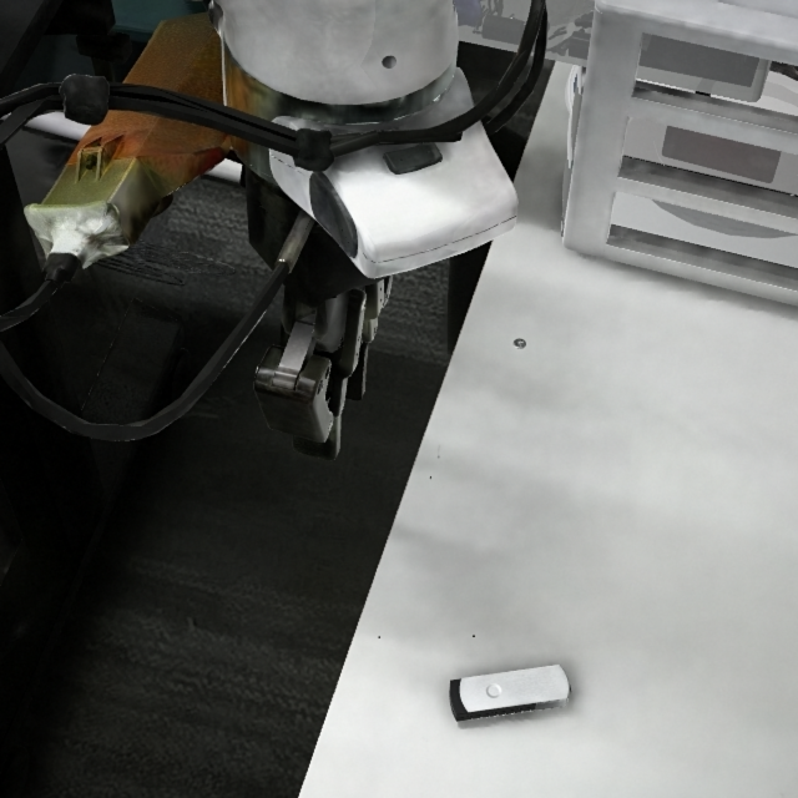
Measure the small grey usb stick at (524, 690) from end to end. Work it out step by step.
Physical size ≈ 5.5 cm
Opposite edges: (450, 701), (569, 684)
Size in the image = √((569 - 450)² + (701 - 684)²) = 120 px
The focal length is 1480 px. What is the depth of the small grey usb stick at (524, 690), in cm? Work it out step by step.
Depth = focal length · physical size / size in the image = 1480 · 5.5 / 120 = 67.8 cm
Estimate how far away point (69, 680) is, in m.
1.602
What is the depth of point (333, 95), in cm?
52.3
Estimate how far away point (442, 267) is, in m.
1.955
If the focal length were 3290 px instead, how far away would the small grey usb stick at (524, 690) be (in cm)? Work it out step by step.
Depth = focal length · physical size / size in the image = 3290 · 5.5 / 120 = 150.8 cm
